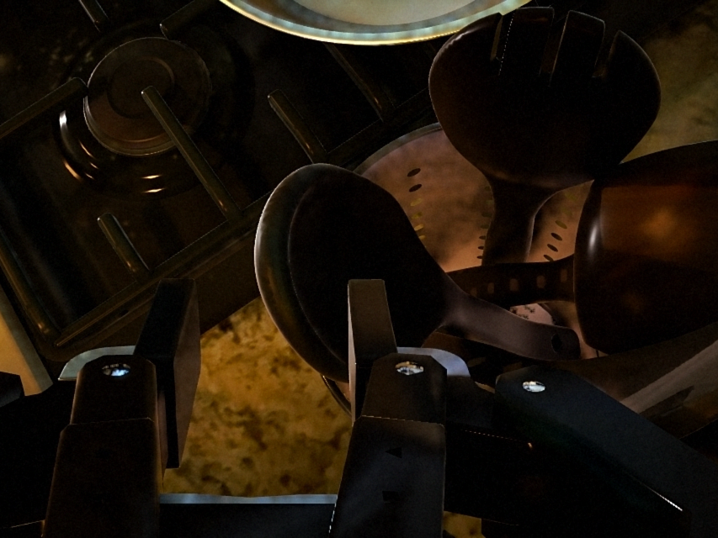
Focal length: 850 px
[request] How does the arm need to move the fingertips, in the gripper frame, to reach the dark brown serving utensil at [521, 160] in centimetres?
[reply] right: 7.6, up: 0.9, forward: 10.5
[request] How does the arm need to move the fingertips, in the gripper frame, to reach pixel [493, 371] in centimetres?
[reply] right: 7.1, down: 6.3, forward: 9.8
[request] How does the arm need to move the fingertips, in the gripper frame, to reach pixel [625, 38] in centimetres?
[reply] right: 8.8, up: 5.2, forward: 6.1
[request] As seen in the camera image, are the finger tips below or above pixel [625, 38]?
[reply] below
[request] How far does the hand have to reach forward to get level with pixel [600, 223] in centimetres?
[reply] 9.0
